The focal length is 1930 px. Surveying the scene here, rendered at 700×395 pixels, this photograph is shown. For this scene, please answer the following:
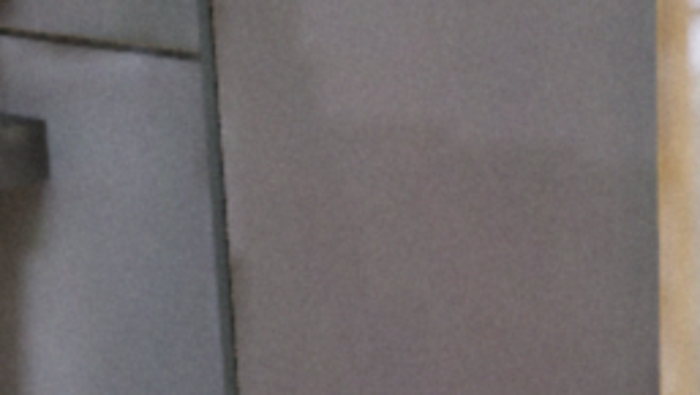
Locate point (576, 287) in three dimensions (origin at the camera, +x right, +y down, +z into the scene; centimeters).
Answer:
(2.6, 1.0, 22.3)

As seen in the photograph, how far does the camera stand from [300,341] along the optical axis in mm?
264

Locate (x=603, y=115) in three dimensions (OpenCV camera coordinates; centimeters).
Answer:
(2.8, -0.9, 21.5)

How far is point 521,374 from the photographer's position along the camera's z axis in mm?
233

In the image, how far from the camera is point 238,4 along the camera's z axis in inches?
10.25

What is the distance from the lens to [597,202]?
0.22m

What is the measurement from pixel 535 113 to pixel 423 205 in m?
0.02

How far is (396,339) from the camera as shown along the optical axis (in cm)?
24.9

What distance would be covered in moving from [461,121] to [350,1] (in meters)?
0.02

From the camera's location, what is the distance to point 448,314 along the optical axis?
24.1 centimetres

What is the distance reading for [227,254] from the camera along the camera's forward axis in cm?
27.3

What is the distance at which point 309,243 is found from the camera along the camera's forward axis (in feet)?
0.85

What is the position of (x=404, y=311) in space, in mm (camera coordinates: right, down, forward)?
(7, 15, 247)

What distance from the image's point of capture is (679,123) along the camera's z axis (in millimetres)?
167
